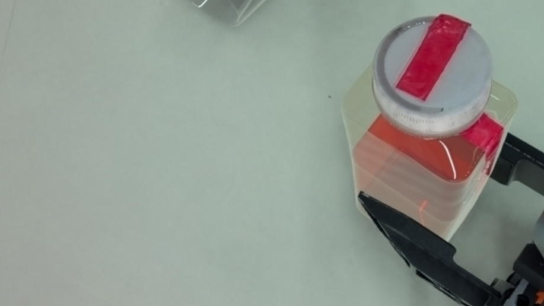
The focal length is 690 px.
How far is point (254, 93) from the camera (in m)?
0.412
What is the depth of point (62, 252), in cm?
38.8
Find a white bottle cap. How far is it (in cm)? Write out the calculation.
Pixel: (420, 56)
Edges: (373, 82), (492, 65)
Apparent size = √((492 − 373)² + (82 − 65)²) = 120 px
Actual size ≈ 3.8 cm
Depth = focal length × actual size / apparent size = 690 × 3.8 / 120 = 21.9 cm
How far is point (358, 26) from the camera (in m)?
0.421
